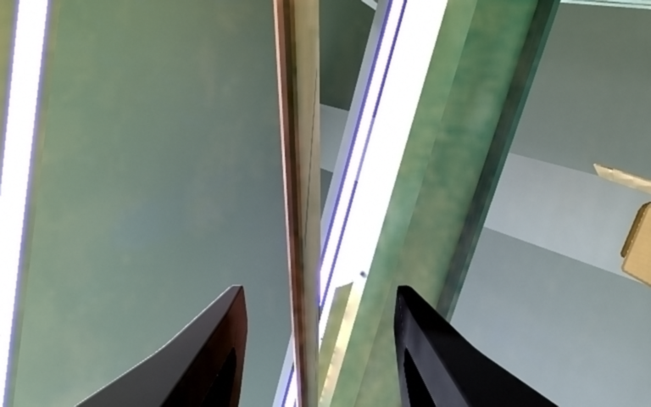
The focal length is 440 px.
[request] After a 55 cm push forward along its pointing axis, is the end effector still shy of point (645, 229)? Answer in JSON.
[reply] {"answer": false}
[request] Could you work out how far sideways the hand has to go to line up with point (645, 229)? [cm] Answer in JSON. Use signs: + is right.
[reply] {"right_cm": 26.8}
